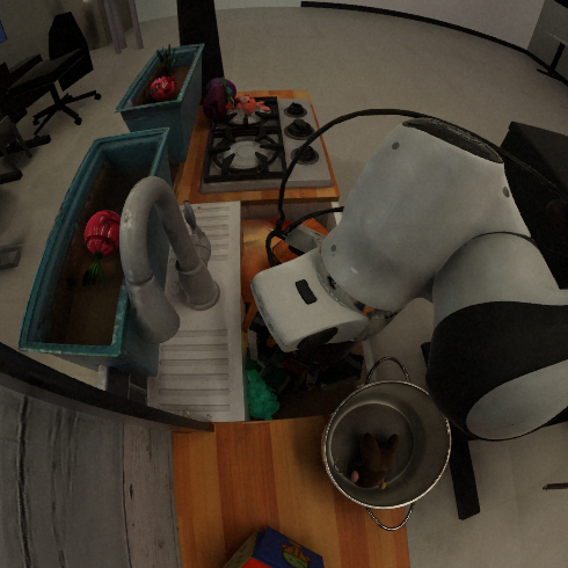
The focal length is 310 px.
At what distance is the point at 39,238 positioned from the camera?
1.143 meters

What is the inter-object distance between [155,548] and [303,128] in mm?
643

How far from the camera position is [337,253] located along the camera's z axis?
220mm

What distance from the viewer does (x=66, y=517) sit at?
0.109 meters

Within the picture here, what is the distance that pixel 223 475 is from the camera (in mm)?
289

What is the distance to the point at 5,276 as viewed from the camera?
1038 millimetres

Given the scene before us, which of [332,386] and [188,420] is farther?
[332,386]

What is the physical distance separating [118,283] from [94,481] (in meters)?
0.172

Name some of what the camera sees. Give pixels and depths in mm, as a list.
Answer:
- red radish (158, 89): 391 mm
- green toy (257, 387): 400 mm
- brown toy (381, 456): 278 mm
- faucet spout (155, 311): 210 mm

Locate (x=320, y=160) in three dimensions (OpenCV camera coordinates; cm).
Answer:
(6.3, -21.4, 50.8)

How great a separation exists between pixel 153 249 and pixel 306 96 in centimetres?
58.4

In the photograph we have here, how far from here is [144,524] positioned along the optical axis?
19.2 cm

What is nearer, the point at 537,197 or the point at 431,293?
the point at 431,293

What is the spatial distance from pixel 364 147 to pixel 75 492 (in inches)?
64.69

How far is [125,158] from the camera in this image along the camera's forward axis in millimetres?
324

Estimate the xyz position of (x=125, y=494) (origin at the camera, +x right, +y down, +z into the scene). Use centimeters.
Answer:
(-12.1, 16.4, 18.1)

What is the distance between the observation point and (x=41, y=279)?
0.208 meters

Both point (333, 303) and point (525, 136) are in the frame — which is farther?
point (525, 136)
